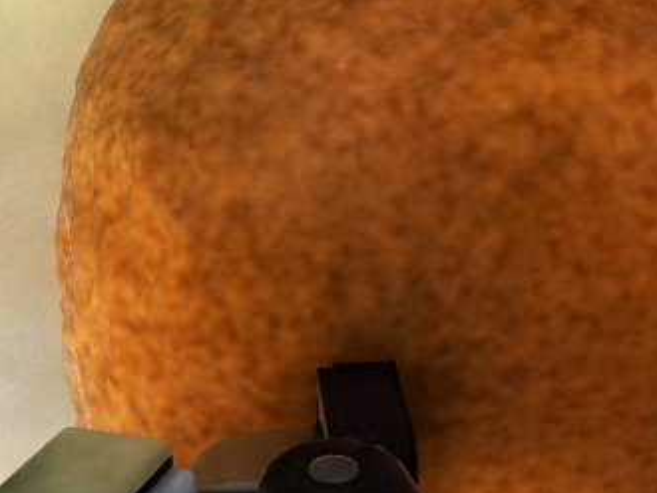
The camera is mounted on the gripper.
Question: Let me know the depth of the surface at (126,247). Report lengths in centimetres.
Answer: Roughly 15 centimetres from the viewpoint.

Question: distance camera the surface at (598,26)
Report lengths in centimetres.
Answer: Depth: 14 centimetres.

Question: Is the surface at (578,340) farther from the camera than the surface at (84,30)? Answer yes or no.
Answer: no

Question: Guess how far the surface at (634,58) is from the lens. Report lengths in centimetres.
Answer: Somewhere near 14 centimetres.

Question: Calculate the distance from the surface at (598,26) to the surface at (578,340). Report lengths in centimetres.
Answer: Around 3 centimetres.

Question: Distance between the surface at (393,165) and the surface at (84,30) please
Report lengths in centimetres.
Answer: That's roughly 9 centimetres.

Question: From the camera, how far is the surface at (393,165)? Report lengths in centimetres.
Answer: Its depth is about 14 centimetres.

